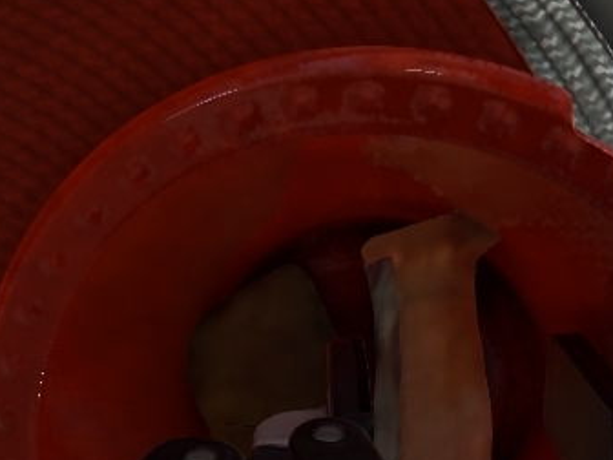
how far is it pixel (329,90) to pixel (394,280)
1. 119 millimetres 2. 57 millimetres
2
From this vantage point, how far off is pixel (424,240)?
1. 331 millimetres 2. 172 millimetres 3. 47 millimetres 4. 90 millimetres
2
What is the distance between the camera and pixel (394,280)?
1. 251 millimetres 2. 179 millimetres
2
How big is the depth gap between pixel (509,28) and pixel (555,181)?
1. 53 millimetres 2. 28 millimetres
1
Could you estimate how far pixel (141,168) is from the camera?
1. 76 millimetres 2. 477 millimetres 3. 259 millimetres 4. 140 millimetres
4
